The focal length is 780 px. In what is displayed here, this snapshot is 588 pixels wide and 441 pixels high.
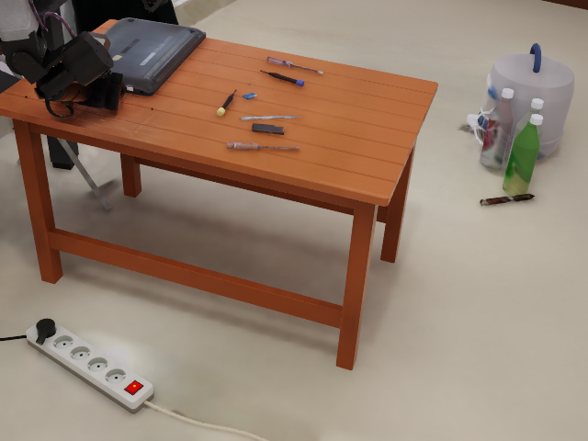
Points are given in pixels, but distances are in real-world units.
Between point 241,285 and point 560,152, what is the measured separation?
1.216 m

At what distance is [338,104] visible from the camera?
59.77 inches

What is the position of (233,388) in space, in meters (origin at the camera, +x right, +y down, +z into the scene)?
(-0.116, 0.323, 1.503)

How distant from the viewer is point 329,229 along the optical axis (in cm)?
193.3

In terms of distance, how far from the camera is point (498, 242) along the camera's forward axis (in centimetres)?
192.6

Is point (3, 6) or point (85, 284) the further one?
point (85, 284)

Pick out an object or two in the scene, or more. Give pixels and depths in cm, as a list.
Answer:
- screwdriver (233, 146): 135.8 cm
- black laptop (193, 48): 167.1 cm
- green bottle (525, 143): 200.1 cm
- white power strip (126, 390): 144.0 cm

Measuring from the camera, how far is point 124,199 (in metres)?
1.989

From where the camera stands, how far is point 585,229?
1989mm

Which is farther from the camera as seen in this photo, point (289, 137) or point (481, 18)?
point (481, 18)

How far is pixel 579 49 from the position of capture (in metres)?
2.927

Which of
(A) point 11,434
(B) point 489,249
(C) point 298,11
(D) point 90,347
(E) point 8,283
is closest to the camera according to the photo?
(A) point 11,434

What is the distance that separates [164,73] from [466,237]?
33.58 inches

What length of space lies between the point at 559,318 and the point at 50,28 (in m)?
1.347

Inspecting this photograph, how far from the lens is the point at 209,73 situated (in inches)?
62.85

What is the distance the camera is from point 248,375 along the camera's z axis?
1531mm

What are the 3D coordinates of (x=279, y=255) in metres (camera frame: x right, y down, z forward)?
(-0.034, 0.083, 1.838)

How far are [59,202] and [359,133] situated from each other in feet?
2.945
